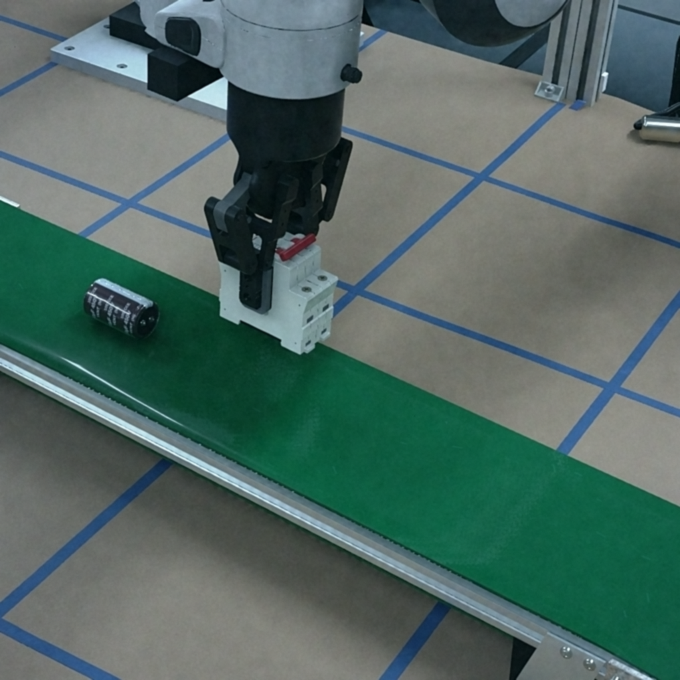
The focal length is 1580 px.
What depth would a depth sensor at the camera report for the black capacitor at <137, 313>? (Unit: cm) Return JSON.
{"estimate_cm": 116.3}
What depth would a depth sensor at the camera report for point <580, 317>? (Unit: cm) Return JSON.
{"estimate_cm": 137.2}
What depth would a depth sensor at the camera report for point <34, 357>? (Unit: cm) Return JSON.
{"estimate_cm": 115.0}
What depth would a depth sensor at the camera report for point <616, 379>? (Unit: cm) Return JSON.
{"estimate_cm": 130.1}
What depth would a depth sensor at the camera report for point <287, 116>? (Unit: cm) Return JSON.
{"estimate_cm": 97.6}
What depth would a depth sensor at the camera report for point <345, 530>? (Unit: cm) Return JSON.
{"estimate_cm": 103.8}
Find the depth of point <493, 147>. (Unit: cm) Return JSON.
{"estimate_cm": 161.1}
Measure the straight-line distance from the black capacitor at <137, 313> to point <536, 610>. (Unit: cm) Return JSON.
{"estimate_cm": 37.9}
